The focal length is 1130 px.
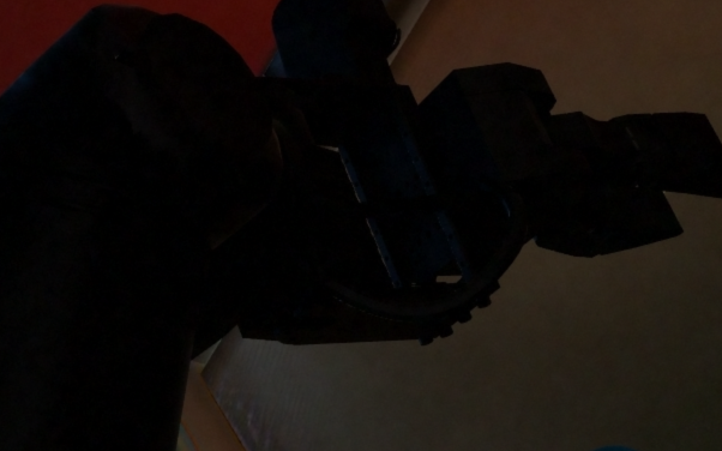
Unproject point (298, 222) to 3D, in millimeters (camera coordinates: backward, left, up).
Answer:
(-367, 20, 1)

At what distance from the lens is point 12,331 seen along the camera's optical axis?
24.9 cm

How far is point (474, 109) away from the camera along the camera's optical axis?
447mm

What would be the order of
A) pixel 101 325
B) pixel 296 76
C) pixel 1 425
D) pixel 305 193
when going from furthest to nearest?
pixel 296 76 → pixel 305 193 → pixel 101 325 → pixel 1 425

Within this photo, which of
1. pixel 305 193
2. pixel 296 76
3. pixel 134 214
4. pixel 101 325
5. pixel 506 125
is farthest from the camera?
pixel 296 76

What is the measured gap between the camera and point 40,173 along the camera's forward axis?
0.950 feet

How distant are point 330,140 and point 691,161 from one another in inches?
6.47

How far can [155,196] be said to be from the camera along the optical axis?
0.979ft

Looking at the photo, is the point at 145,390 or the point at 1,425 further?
the point at 145,390

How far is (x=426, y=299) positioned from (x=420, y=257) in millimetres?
49

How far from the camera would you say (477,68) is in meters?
0.46

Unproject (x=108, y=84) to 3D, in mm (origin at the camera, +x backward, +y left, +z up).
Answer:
(-292, 66, 37)

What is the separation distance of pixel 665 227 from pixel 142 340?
373mm

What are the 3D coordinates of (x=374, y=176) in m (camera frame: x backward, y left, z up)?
(-0.482, -0.006, 0.021)

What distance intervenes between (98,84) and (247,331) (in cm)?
12.6

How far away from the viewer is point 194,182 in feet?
0.98

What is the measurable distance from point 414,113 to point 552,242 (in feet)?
0.40

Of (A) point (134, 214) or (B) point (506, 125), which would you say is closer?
(A) point (134, 214)

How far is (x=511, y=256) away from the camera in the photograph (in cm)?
39.3

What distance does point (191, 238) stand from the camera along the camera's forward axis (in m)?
0.31

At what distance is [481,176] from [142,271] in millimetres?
192

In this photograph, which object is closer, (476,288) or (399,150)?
(476,288)

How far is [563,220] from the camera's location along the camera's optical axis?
0.52 meters
